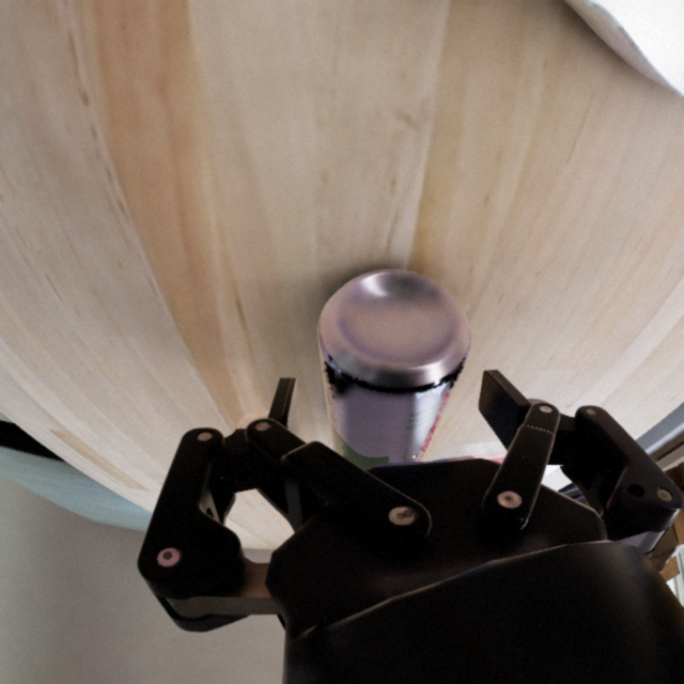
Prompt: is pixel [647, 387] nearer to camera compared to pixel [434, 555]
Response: no

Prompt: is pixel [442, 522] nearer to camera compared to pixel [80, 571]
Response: yes

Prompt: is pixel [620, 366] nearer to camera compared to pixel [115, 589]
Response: yes

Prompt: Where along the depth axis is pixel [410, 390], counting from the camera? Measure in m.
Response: 0.102

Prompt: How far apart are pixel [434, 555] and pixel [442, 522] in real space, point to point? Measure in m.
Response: 0.010

